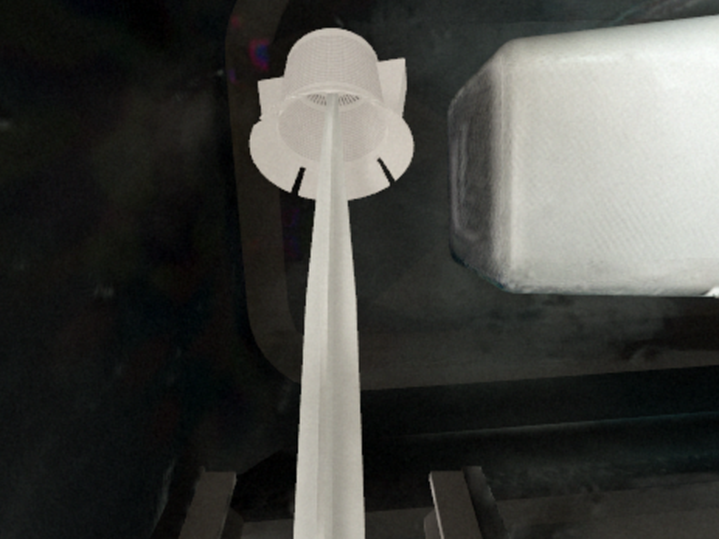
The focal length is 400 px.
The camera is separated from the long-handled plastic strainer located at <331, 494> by 142 mm.
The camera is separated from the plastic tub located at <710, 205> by 167 mm.
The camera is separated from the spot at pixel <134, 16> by 152 mm.
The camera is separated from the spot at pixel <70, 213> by 124 mm.
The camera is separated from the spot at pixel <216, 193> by 216 mm.
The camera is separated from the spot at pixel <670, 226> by 169 mm.
